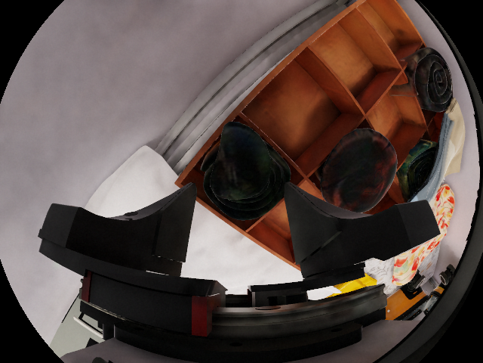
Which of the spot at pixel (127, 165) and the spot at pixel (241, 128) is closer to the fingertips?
spot at pixel (241, 128)
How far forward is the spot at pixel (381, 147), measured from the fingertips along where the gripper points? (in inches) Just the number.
0.3
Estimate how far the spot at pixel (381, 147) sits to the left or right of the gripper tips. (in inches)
4.8 right
